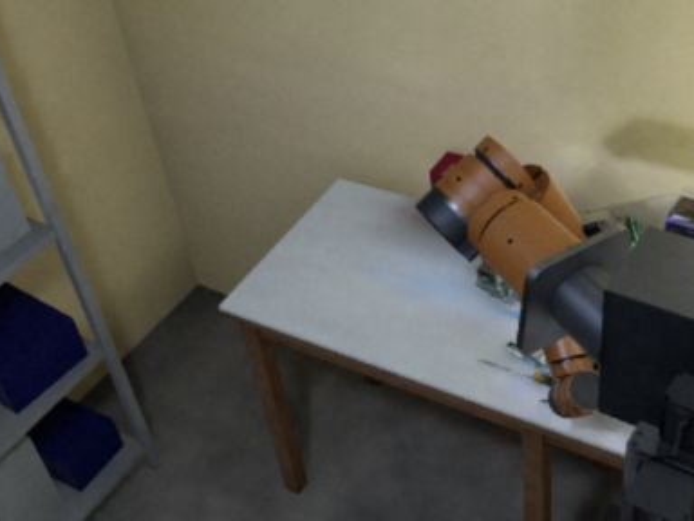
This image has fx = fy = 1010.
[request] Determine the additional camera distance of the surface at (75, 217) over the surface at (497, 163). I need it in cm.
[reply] Roughly 141 centimeters farther from the camera.
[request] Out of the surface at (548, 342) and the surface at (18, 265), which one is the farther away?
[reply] My answer is the surface at (18, 265).
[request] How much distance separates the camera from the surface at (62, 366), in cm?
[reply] The camera is 268 centimeters from the surface at (62, 366).
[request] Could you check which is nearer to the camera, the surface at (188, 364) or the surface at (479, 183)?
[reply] The surface at (479, 183) is nearer.
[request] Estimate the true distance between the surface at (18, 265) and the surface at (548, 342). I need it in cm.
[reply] About 136 centimeters, straight-line.
